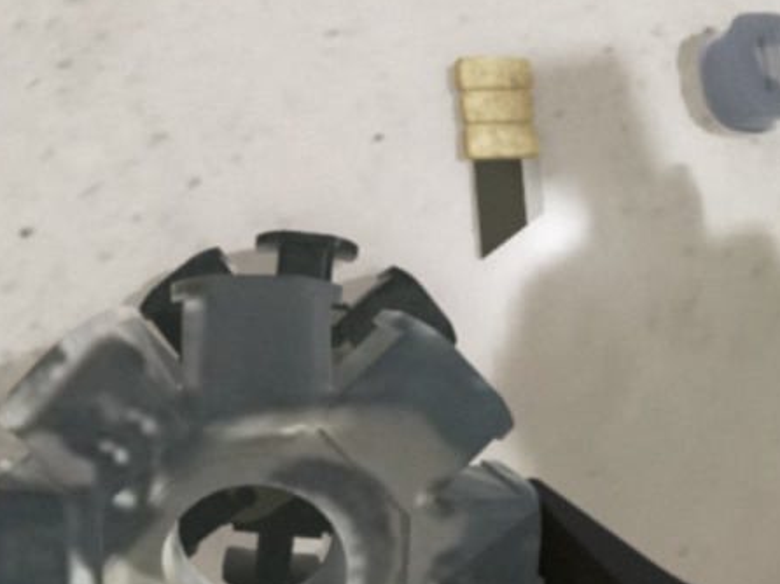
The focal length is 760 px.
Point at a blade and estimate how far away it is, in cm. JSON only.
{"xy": [492, 137], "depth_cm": 17.9}
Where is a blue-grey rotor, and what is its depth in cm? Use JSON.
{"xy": [98, 397], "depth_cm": 9.2}
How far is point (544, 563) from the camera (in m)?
0.090
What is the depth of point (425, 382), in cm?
9.3
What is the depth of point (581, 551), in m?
0.080
